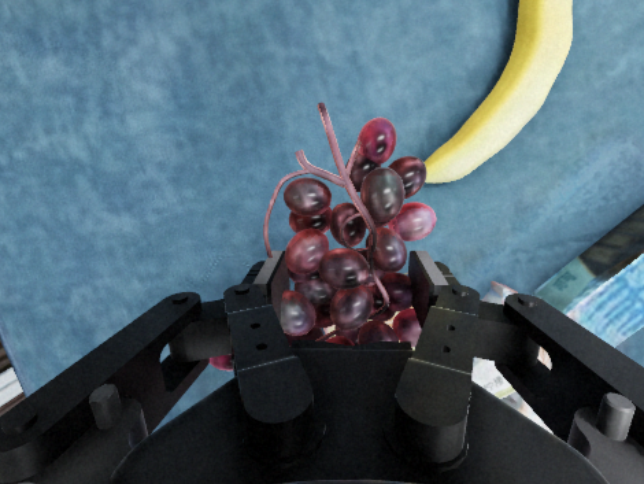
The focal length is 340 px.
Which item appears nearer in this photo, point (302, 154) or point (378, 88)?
point (302, 154)

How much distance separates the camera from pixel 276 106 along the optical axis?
11.75 inches

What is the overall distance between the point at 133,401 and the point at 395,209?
0.099m

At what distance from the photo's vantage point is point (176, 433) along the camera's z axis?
6.4 cm

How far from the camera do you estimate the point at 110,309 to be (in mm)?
346

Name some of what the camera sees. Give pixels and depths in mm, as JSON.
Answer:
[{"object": "dark red grapes", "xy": [350, 305], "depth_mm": 135}, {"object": "yellow banana", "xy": [506, 118], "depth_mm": 251}]

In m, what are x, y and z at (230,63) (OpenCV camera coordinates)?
(-0.079, -0.155, 0.295)

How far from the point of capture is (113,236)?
0.331m

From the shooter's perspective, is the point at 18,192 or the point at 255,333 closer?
the point at 255,333

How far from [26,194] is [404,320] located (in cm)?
37.3

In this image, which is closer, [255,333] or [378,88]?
[255,333]

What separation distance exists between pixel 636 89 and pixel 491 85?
0.381 ft

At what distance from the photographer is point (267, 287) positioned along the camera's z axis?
4.77 inches

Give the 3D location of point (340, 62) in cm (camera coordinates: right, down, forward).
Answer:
(1.6, -15.3, 28.7)

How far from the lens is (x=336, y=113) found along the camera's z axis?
29.5 centimetres

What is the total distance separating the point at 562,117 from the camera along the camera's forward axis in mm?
280

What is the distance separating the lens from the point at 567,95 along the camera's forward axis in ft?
0.907

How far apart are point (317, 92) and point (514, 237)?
0.217 m
